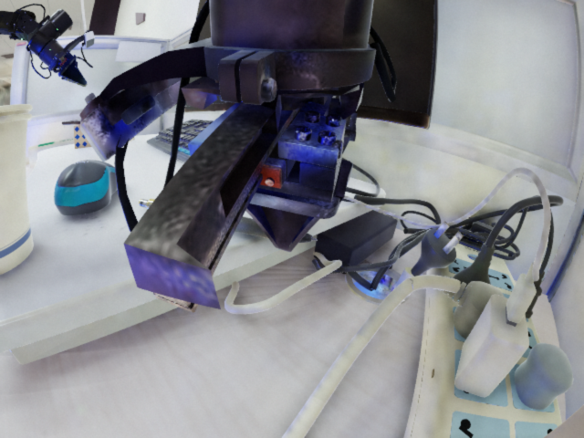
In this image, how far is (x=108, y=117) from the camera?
0.084 m

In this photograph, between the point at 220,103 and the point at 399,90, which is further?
the point at 220,103

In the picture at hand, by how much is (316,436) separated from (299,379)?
3.8cm

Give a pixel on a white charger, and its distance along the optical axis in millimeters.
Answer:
(488, 337), 76 millimeters

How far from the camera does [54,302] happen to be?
74 mm

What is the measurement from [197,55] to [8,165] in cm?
11.7

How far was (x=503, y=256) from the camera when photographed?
0.188 meters

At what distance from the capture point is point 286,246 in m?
0.146

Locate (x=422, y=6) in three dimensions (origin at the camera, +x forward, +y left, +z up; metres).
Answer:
(0.158, -0.123, 0.200)

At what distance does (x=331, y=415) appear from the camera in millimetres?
105

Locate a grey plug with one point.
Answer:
[530, 378]

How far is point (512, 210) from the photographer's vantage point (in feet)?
0.424

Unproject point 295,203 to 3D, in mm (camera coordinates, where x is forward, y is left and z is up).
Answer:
(77, -1, 5)

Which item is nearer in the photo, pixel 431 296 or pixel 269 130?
pixel 269 130

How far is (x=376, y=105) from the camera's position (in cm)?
22.3

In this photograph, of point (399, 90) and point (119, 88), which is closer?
point (119, 88)

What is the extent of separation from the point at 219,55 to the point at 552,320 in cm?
36.2

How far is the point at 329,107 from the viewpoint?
88mm

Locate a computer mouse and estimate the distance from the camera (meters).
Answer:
(93, 178), 0.156 meters

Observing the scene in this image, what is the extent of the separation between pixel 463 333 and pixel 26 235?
26.7 cm
